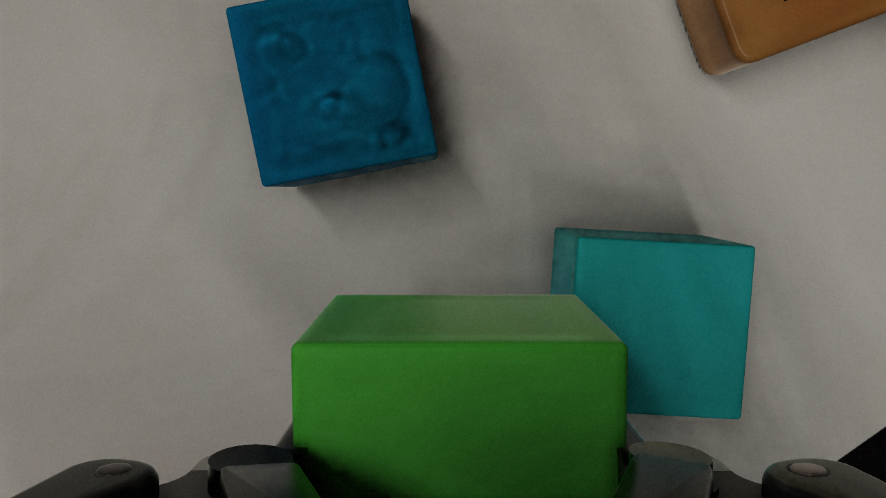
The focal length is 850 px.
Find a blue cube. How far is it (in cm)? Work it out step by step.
Pixel: (312, 104)
Endpoints: (244, 100), (420, 66)
Span in pixels = sqrt((420 - 244)**2 + (100 - 66)**2) = 179 px
Real span ~ 5.3 cm
Distance = focal length * real span / span in pixels = 850 * 5.3 / 179 = 25.2 cm
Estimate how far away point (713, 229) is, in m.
0.311
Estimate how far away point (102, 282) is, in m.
0.312
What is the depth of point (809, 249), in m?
0.312
